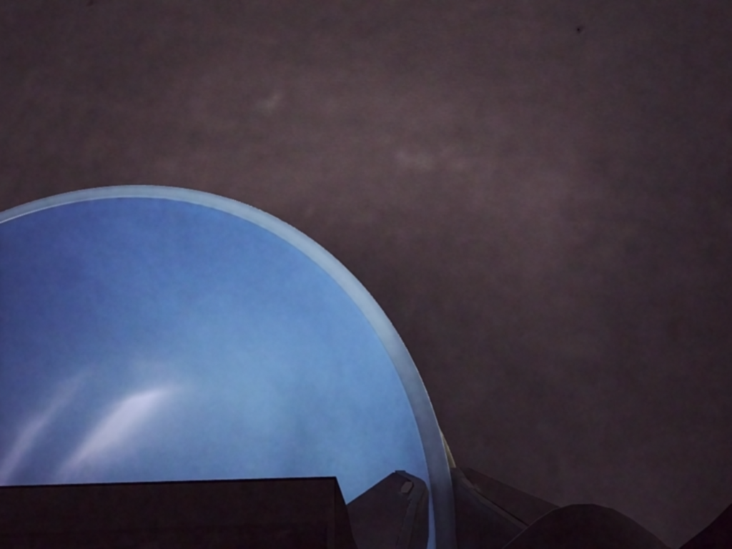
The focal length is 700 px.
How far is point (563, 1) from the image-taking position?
0.286m

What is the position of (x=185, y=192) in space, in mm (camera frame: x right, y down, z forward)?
(-34, -15, 132)

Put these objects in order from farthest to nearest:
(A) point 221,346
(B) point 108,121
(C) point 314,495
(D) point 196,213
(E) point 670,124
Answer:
(B) point 108,121 > (E) point 670,124 > (A) point 221,346 > (D) point 196,213 > (C) point 314,495

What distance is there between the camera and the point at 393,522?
7.6cm

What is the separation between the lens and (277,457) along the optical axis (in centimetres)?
15.6

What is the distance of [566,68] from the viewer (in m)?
0.268

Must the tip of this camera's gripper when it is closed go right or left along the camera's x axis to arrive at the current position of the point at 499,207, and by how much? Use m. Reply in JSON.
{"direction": "right", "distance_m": 0.037}

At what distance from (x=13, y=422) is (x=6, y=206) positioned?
0.499ft

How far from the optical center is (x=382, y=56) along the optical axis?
0.947ft

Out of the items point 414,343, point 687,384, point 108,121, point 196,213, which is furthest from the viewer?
point 108,121

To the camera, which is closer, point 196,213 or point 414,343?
point 196,213

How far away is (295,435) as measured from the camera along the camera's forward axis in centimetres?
15.5

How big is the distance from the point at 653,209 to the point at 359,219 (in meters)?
0.100

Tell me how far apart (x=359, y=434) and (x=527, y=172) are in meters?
0.140

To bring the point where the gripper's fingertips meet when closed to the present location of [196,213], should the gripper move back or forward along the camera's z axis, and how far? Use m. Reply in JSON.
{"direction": "forward", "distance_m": 0.024}

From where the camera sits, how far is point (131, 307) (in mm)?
159

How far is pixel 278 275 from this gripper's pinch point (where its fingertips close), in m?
0.052

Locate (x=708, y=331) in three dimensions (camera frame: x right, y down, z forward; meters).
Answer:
(0.103, 0.017, 0.209)

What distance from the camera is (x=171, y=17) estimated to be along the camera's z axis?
32.5cm

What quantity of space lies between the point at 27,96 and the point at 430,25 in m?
0.183

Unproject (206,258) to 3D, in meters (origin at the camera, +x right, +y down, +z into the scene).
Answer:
(-0.033, -0.003, 0.145)

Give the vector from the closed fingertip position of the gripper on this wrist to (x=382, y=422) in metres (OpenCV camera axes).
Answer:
(-0.007, -0.008, 0.022)

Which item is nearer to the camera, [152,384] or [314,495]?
[314,495]

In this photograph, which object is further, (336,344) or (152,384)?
(152,384)

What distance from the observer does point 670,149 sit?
0.796 feet

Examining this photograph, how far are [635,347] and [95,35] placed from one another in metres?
0.275

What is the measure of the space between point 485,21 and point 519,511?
0.250 m
